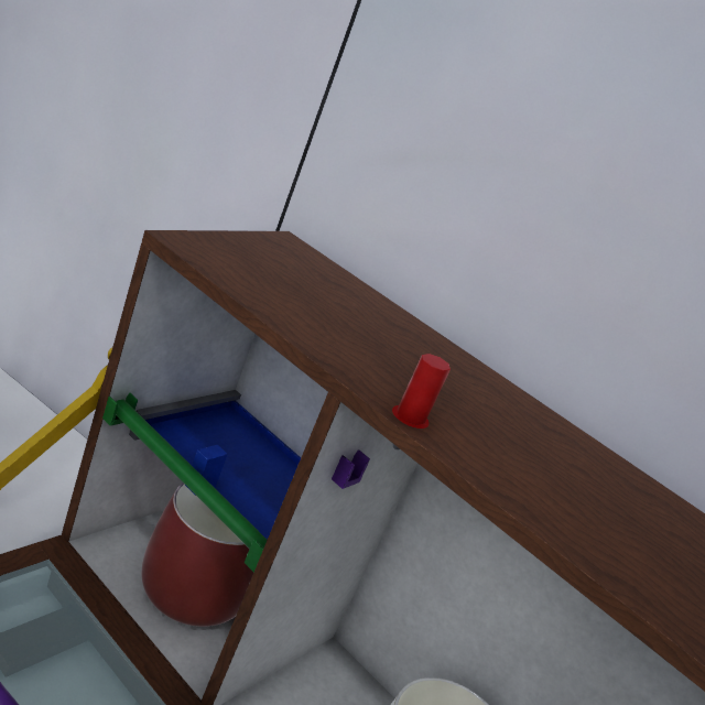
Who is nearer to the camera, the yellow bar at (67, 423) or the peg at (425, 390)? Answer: The peg is the nearer one.
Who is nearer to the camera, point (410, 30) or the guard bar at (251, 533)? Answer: The guard bar at (251, 533) is the nearer one.
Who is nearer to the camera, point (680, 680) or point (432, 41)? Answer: Point (680, 680) is the nearer one.
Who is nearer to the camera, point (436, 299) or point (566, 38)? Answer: Point (566, 38) is the nearer one.
